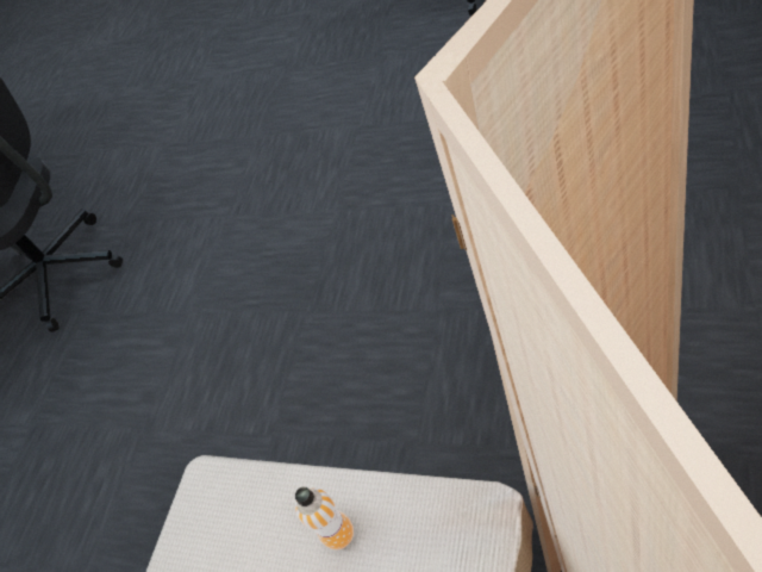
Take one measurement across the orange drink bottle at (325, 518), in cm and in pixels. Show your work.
True size ≈ 5.5 cm
Edge pixels: (314, 531), (336, 508)
Size in pixels = √((336 − 314)² + (531 − 508)²) = 32 px
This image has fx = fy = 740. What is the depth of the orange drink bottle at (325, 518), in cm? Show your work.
Distance from the camera = focal length × true size / size in pixels = 740 × 5.5 / 32 = 127.2 cm
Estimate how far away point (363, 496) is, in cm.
145.6
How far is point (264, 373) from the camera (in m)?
2.618
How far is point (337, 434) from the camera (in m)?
2.390
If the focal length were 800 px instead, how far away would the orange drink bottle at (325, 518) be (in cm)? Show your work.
Distance from the camera = focal length × true size / size in pixels = 800 × 5.5 / 32 = 137.5 cm
